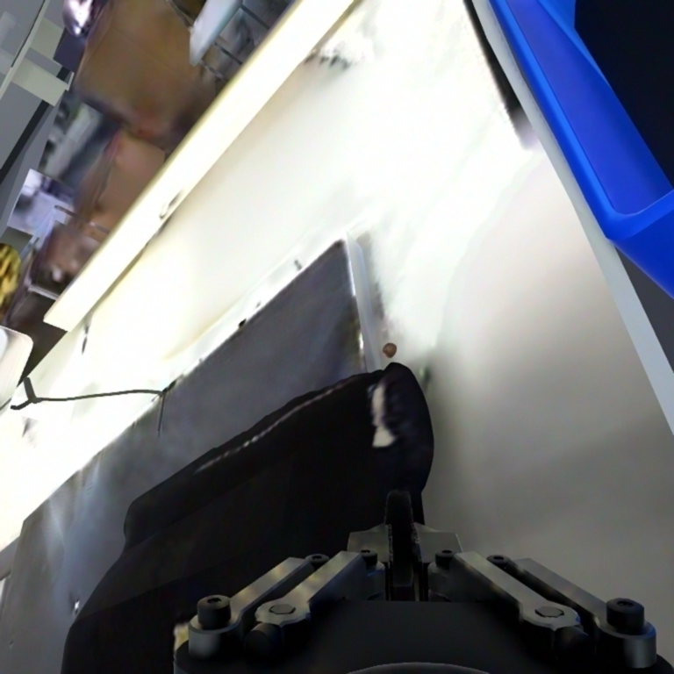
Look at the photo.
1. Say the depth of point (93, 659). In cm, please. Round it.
Approx. 34 cm
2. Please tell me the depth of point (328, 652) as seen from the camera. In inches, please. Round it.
Approx. 5 in
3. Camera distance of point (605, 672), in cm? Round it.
Approx. 11 cm
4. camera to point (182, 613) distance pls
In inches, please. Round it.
Approx. 12 in
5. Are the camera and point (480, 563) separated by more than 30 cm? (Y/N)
N
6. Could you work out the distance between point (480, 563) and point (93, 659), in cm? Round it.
Approx. 28 cm
